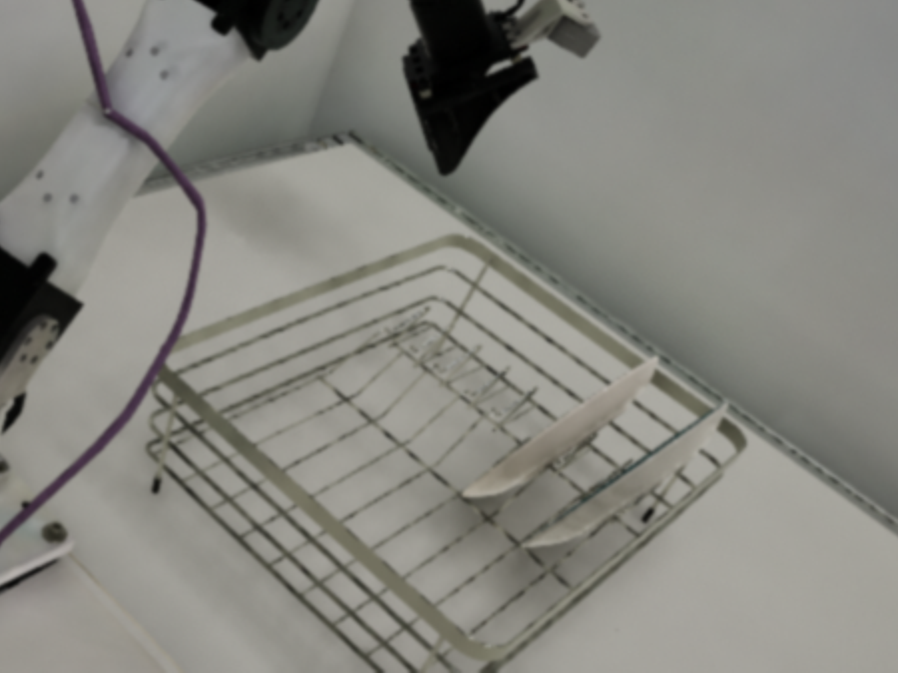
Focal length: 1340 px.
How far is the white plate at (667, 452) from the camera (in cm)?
95.2
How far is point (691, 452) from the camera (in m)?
0.934
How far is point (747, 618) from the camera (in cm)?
105.9
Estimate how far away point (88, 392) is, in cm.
103.2
